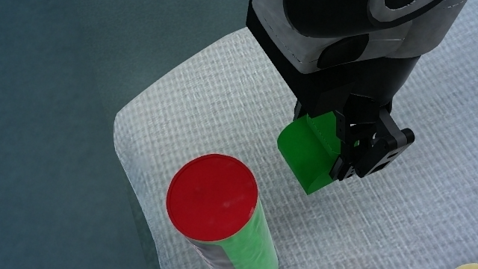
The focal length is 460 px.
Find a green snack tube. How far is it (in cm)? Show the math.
Location: (210, 212)
Endpoints: (178, 230), (262, 206)
Size in pixels = √((262 - 178)² + (230 - 206)²) = 87 px
Real size ≈ 6.5 cm
Distance = focal length × real size / size in pixels = 460 × 6.5 / 87 = 34.4 cm
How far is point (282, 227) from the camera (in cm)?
52.0
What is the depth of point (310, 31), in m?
0.19
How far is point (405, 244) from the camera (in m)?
0.49
